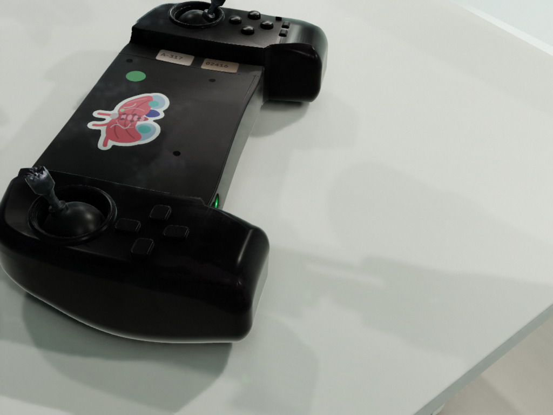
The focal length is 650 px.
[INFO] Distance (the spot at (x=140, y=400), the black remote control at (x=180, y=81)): 173 millimeters
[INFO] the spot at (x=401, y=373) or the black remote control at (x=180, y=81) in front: The spot at (x=401, y=373)
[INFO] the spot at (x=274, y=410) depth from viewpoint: 243 millimeters
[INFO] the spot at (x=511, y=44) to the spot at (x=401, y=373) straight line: 312 millimeters
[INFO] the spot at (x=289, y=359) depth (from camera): 260 millimeters
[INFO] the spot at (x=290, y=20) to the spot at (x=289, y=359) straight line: 205 millimeters
